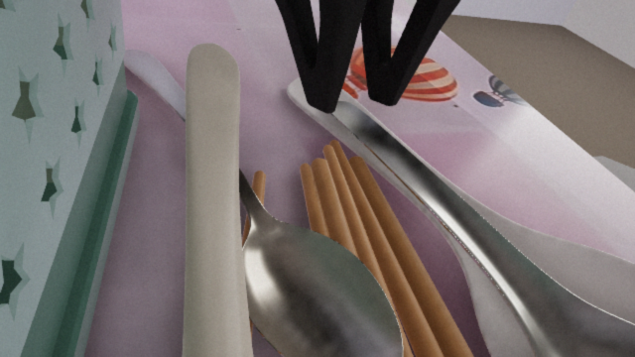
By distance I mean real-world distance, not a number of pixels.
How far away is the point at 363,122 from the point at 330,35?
43 mm

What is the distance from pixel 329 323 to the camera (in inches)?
3.64

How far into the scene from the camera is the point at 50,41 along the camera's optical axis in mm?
65

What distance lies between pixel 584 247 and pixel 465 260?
0.127 ft

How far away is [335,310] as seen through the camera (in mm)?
95

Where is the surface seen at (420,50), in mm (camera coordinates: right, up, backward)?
(36, 45, -139)

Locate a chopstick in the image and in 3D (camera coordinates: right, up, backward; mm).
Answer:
(334, 224), at (5, -13, -116)

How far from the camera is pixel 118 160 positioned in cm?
11.3

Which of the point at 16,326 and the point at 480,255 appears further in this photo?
the point at 480,255

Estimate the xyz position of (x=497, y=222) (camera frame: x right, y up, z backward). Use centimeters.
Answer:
(5.7, -1.4, -12.7)

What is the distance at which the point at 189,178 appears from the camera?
99 millimetres

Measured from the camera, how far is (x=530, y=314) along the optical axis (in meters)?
0.104

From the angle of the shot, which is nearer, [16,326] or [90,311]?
[16,326]

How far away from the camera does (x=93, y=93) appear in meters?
0.093

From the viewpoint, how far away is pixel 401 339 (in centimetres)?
8.4

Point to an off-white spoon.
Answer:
[209, 98]

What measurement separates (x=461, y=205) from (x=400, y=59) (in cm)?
5.8

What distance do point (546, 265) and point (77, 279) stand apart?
12.6cm

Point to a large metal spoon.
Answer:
(563, 326)

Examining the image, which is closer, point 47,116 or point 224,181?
point 47,116
